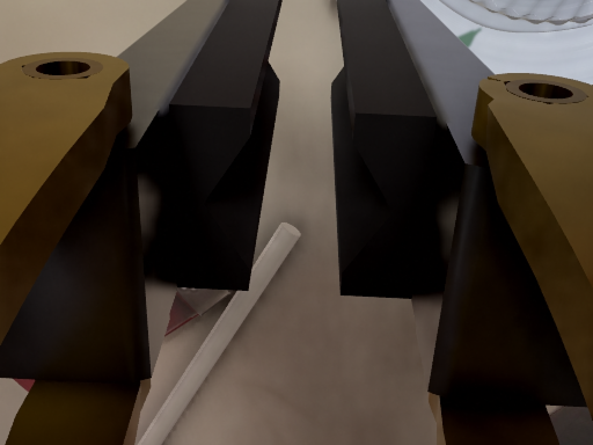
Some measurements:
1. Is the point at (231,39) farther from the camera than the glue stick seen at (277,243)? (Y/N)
N.
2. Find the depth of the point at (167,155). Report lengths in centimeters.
6.6 centimeters.
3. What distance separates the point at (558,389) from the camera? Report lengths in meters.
0.061 meters.
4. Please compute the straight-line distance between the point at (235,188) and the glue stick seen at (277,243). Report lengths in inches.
5.2 inches.
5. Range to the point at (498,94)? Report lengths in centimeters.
5.3 centimeters.
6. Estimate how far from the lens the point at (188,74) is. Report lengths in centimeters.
7.4 centimeters.
